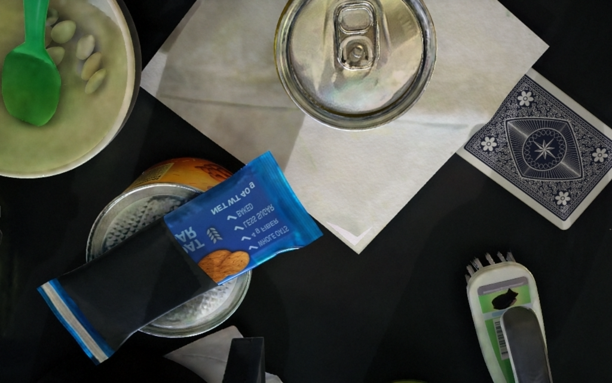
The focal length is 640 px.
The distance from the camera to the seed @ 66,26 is 345 millimetres.
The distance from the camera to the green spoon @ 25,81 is 338 millimetres.
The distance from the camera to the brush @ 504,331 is 341 millimetres.
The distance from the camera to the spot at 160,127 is 372 millimetres.
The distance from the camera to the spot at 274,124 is 365 millimetres.
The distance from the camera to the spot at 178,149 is 376 millimetres.
